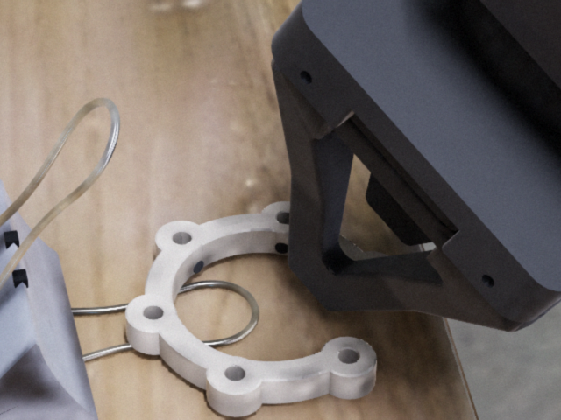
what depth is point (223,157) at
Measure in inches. The camera is 18.8 in from point (223,157).
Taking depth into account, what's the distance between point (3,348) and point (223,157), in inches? My estimate is 3.8 in.
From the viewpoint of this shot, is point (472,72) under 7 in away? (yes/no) No.
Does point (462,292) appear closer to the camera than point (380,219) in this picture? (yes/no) Yes.
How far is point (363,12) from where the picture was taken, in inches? It's about 13.2 in away.
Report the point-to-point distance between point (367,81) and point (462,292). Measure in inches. Close to 2.2 in.
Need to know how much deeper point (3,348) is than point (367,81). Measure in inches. That's about 2.9 in.
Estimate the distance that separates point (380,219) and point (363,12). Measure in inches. roughly 5.2 in
